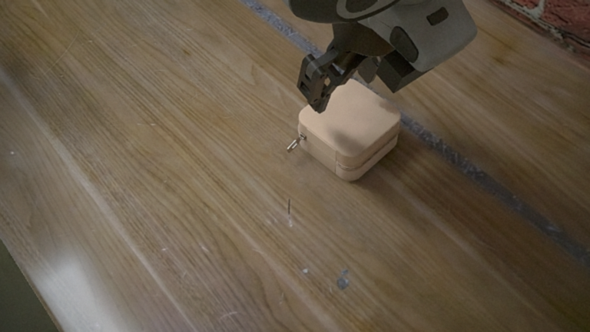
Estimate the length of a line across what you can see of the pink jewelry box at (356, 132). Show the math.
Physical span: about 11.8 cm
Edges: (304, 107), (390, 149)
Apparent span = sqrt((390 - 304)^2 + (149 - 107)^2) = 96 px
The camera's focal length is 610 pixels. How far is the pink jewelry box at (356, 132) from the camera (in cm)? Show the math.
Depth = focal length * physical span / apparent span = 610 * 11.8 / 96 = 75.0 cm
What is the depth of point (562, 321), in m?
0.63
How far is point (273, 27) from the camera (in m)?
0.90
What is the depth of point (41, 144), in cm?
78.3
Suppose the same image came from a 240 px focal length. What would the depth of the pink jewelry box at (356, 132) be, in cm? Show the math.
Depth = focal length * physical span / apparent span = 240 * 11.8 / 96 = 29.5 cm
